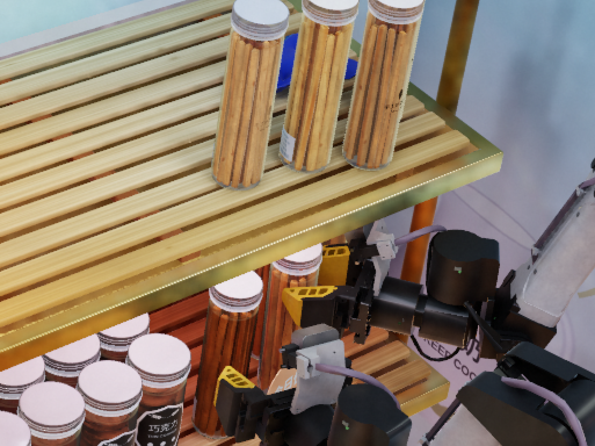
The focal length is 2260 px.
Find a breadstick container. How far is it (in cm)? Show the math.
Position in the image: (369, 121)
Opposite edges: (353, 85), (404, 95)
Size in pixels = sqrt((404 - 353)^2 + (95 - 85)^2) = 52 px
Physical size: about 5.2 cm
Distance from the camera = focal length * physical size / size in pixels = 2260 * 5.2 / 52 = 226.0 cm
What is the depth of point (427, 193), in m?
2.39
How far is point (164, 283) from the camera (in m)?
2.17
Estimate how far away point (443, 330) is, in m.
2.41
